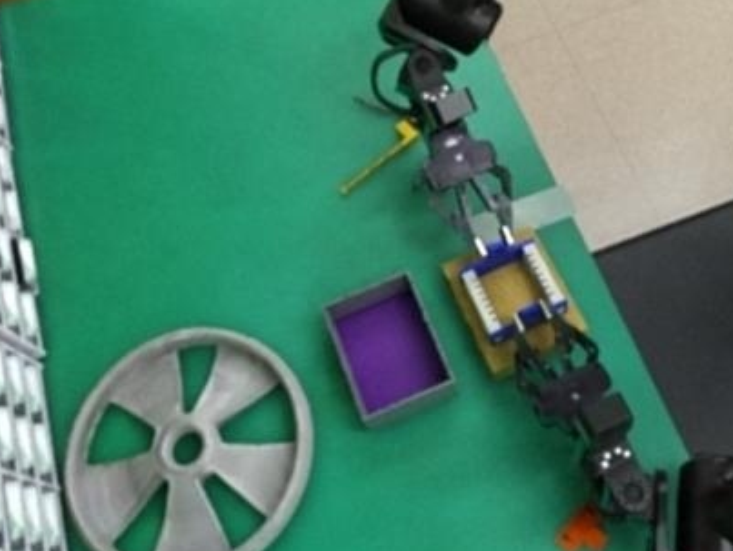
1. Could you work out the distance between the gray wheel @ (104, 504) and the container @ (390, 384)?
0.360 meters
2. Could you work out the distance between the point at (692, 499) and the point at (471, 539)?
0.254 meters
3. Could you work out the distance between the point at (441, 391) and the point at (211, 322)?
0.323 meters
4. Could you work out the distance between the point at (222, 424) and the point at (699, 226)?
1.074 meters
